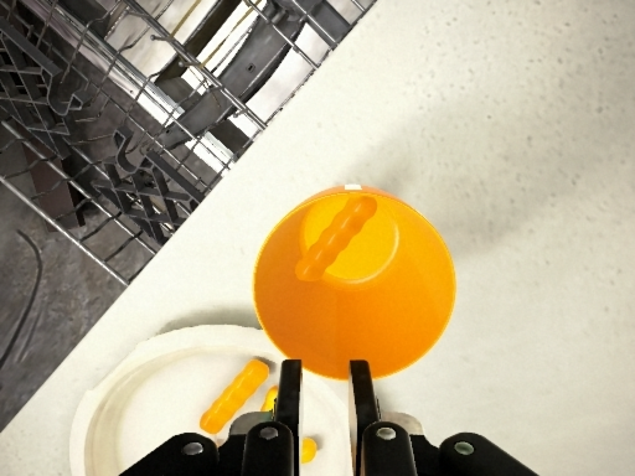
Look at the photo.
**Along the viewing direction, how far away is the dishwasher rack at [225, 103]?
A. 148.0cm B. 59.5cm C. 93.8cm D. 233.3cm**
B

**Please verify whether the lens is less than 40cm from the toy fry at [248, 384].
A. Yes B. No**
A

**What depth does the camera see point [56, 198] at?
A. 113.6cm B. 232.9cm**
A

